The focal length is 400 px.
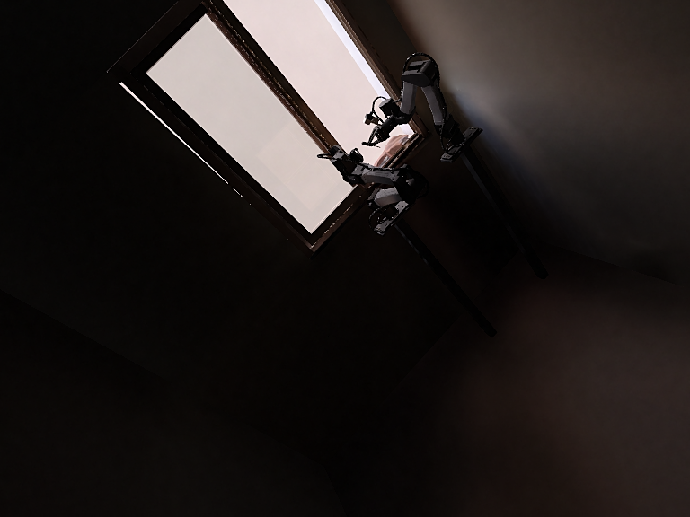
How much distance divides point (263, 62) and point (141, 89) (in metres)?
0.497

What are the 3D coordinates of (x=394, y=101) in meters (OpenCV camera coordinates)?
(0.229, -0.721, 1.820)

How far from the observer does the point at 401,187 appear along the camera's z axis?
1.476 m

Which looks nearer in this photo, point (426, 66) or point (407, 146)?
point (426, 66)

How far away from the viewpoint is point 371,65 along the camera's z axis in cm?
191.6

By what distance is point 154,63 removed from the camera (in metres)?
1.525

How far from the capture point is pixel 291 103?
176.8 centimetres

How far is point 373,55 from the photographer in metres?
1.835

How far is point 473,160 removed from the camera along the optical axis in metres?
1.860

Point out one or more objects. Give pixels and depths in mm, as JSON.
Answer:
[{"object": "window track", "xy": [351, 207], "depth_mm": 2031}]

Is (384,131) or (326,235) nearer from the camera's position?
(384,131)

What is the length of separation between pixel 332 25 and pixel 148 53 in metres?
0.897

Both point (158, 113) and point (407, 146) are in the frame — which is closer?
point (158, 113)

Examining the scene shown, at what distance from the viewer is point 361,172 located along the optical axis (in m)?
1.605

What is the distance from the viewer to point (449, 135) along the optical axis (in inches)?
69.51

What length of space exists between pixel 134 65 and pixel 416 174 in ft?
3.748

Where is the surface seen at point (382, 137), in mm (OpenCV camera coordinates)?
(179, -579, 1896)

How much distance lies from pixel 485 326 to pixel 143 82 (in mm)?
2030
